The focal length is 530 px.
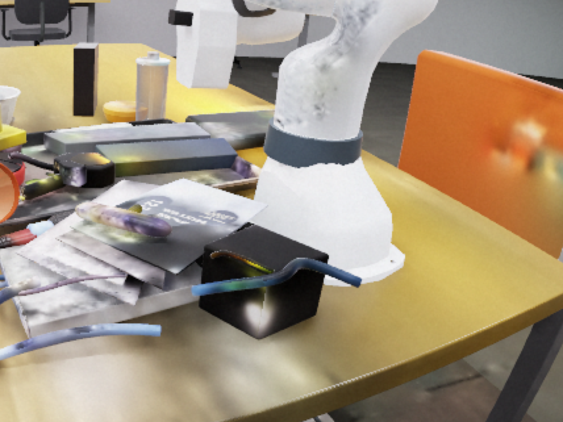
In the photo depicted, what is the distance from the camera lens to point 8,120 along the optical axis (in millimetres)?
898

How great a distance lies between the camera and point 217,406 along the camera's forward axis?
0.403 m

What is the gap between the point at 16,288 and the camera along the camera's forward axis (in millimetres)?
418

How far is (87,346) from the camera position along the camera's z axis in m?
0.438

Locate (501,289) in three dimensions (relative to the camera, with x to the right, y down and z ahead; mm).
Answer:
(282, 99, 637)

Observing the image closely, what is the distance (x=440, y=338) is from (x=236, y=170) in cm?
46.1

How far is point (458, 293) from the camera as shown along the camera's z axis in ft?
2.022

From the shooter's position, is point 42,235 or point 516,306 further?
point 516,306

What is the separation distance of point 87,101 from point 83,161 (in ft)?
1.230

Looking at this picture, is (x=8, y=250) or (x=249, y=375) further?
(x=8, y=250)

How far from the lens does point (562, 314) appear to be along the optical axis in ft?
2.258

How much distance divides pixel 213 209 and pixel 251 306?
0.476ft

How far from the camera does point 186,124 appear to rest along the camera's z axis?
98.5 cm

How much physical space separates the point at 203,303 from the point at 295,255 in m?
0.103

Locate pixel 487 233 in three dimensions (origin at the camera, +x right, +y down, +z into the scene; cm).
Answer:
(32.1, 3.5, 79.0)

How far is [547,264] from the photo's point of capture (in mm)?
718

